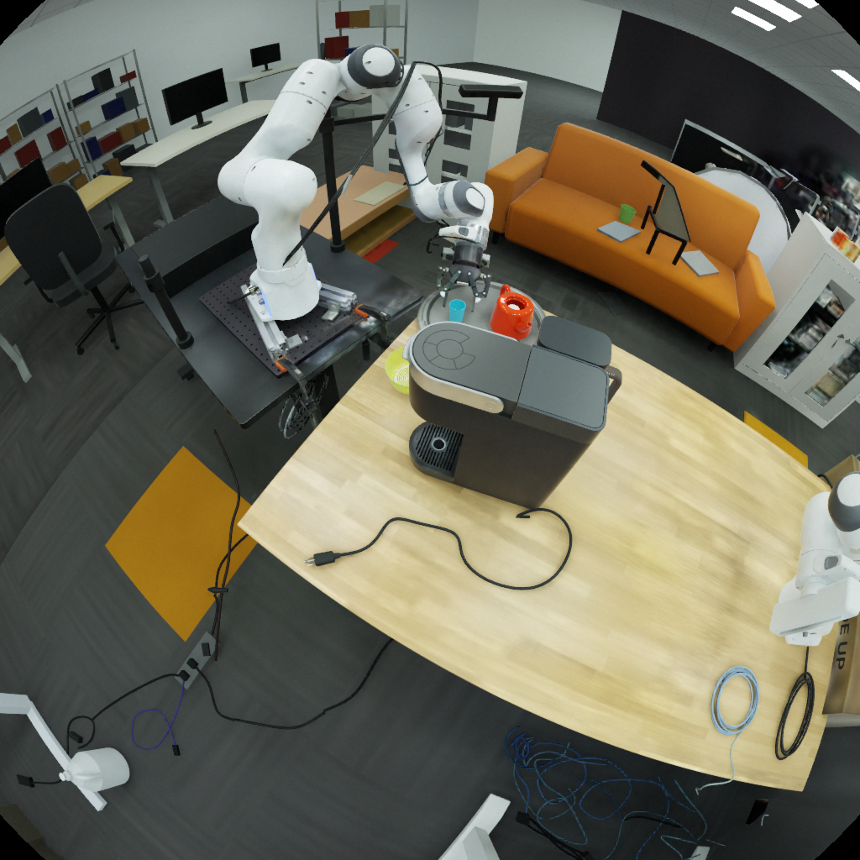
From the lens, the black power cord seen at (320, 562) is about 669 millimeters away.
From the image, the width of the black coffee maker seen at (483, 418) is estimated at 274 millimeters.
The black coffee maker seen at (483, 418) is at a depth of 559 millimeters.
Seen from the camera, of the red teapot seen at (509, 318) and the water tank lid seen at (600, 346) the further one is the red teapot.
